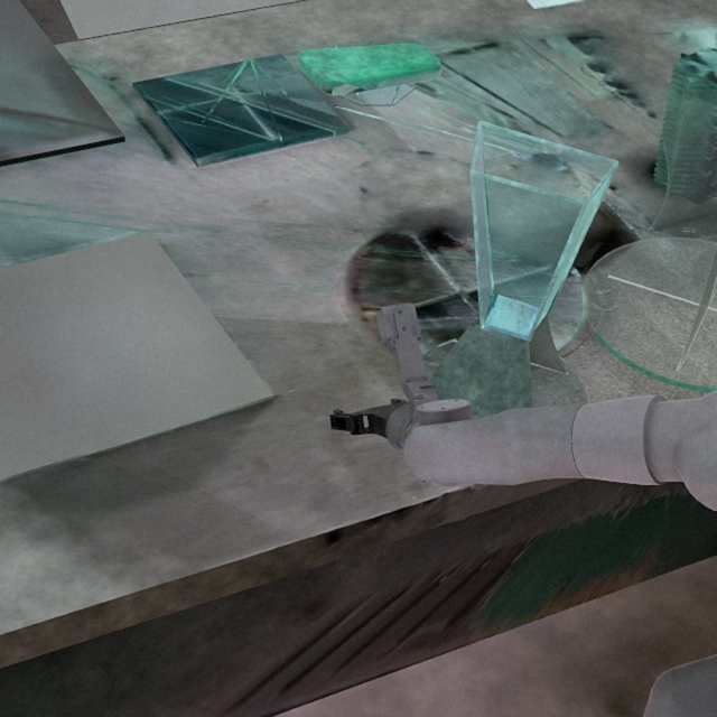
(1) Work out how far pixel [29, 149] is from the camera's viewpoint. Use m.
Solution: Approximately 2.30 m
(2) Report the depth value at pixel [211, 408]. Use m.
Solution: Approximately 1.92 m
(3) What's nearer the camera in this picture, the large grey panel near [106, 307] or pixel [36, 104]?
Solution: The large grey panel near [106, 307]
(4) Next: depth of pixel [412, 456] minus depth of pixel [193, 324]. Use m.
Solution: Approximately -0.40 m
